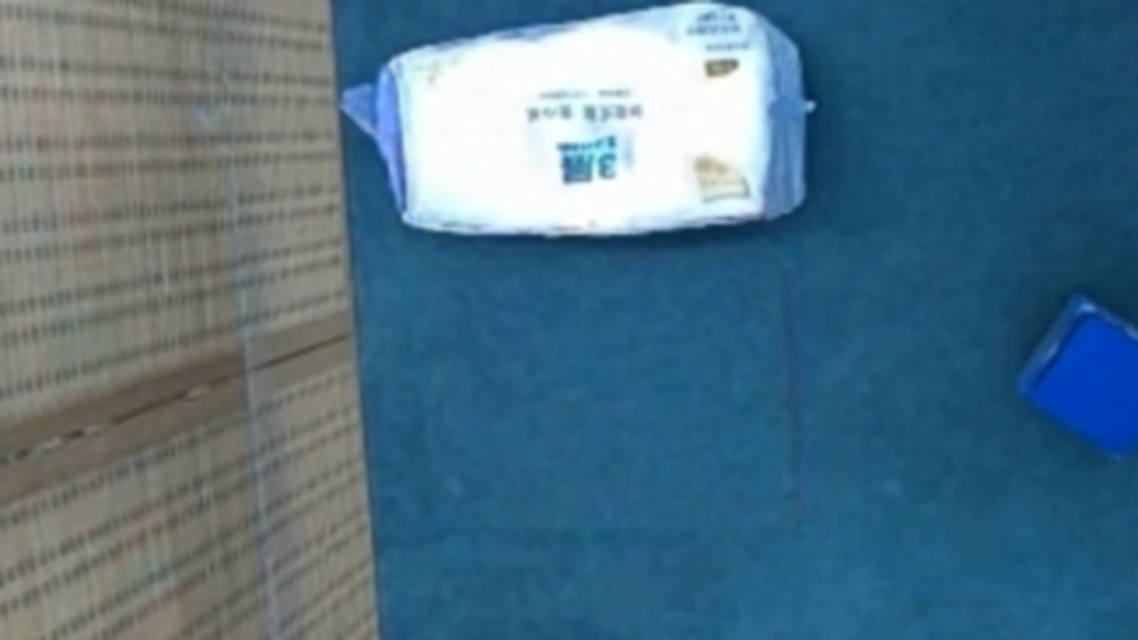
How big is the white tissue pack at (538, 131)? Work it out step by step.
True size ~ 24.4 cm
Edges: (378, 149), (810, 101)
Size in pixels = sqrt((810 - 378)**2 + (149 - 101)**2) = 435 px
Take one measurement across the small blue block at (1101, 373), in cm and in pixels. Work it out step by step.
True size ~ 6.6 cm
Edges: (1066, 426), (1134, 325)
Size in pixels = sqrt((1134 - 1066)**2 + (426 - 325)**2) = 122 px
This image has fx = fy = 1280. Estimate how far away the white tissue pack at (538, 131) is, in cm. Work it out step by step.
Distance = focal length * true size / size in pixels = 1280 * 24.4 / 435 = 71.8 cm
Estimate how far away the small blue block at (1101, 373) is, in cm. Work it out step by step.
Distance = focal length * true size / size in pixels = 1280 * 6.6 / 122 = 69.2 cm
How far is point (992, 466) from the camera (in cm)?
74.3
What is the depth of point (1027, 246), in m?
0.728
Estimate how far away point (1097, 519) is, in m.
0.733
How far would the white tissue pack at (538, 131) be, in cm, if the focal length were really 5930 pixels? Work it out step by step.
Distance = focal length * true size / size in pixels = 5930 * 24.4 / 435 = 332.6 cm
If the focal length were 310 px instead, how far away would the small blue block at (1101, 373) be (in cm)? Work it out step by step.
Distance = focal length * true size / size in pixels = 310 * 6.6 / 122 = 16.8 cm
